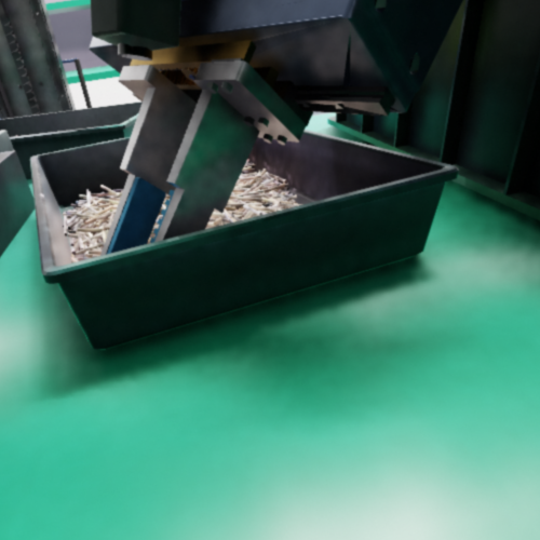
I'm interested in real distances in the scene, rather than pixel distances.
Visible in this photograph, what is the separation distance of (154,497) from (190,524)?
1.4cm

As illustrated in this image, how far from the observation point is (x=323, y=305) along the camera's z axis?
0.650ft

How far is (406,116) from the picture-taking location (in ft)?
1.292

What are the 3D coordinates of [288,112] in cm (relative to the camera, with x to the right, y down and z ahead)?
(0.5, -5.3, 18.0)

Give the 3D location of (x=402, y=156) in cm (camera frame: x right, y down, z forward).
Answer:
(6.2, -5.0, 24.2)

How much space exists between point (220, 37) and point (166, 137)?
0.053 metres

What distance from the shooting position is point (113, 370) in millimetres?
163

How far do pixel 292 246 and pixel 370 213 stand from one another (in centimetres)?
3.8

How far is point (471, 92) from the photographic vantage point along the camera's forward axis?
320 mm

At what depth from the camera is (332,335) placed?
6.93 inches

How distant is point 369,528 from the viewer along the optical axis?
0.098 metres

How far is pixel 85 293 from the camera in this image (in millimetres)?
160

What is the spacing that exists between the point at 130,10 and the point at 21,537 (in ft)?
0.537

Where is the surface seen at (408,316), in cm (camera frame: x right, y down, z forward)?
(5.5, 2.2, 18.5)

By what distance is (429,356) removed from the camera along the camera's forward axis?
16.0 cm

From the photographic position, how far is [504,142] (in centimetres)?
29.2
